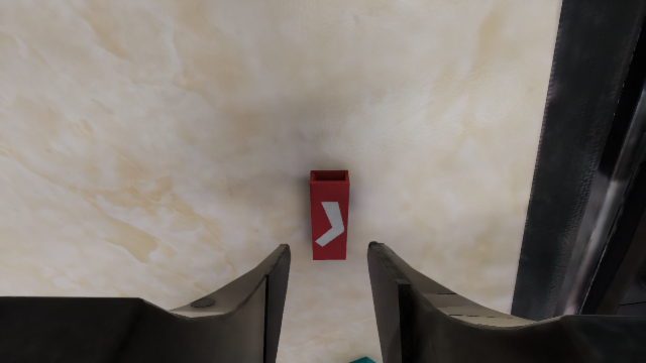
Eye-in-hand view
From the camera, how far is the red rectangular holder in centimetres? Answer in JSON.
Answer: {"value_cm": 16.4}
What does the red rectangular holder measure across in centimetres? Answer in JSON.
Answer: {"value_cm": 2.0}
